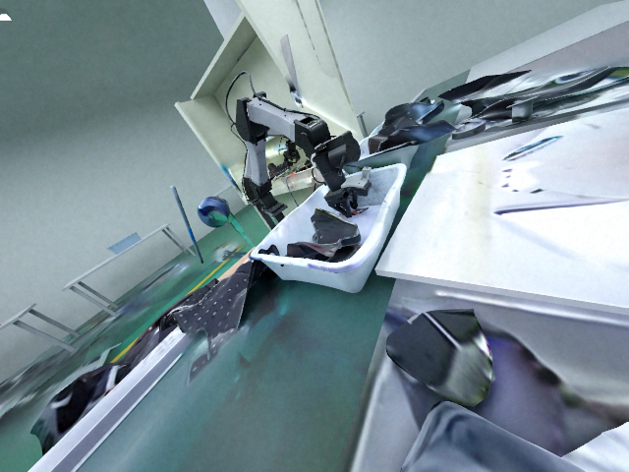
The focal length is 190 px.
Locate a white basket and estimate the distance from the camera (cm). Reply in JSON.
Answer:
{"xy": [286, 234], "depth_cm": 54.1}

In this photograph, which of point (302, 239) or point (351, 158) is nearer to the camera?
point (351, 158)

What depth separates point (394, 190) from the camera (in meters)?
0.411

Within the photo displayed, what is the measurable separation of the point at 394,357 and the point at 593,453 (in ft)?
0.439

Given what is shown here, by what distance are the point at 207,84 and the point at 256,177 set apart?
1123mm

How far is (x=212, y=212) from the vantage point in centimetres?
165.3

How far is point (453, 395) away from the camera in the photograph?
0.581 ft

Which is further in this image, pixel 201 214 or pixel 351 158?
pixel 201 214

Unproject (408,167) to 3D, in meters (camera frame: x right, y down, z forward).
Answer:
(0.354, -0.258, 0.704)

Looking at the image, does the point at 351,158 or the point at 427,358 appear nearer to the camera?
the point at 427,358

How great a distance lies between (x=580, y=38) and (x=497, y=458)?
1999 millimetres

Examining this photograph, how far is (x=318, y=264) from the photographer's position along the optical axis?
30.7cm

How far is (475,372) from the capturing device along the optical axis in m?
0.187

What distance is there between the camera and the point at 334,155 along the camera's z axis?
46.0cm

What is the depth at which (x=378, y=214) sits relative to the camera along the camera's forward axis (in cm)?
36.8

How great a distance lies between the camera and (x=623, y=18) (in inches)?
37.49

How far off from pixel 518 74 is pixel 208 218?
227.6 centimetres

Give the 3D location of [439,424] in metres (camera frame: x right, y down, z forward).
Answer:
(0.102, 0.153, 0.152)
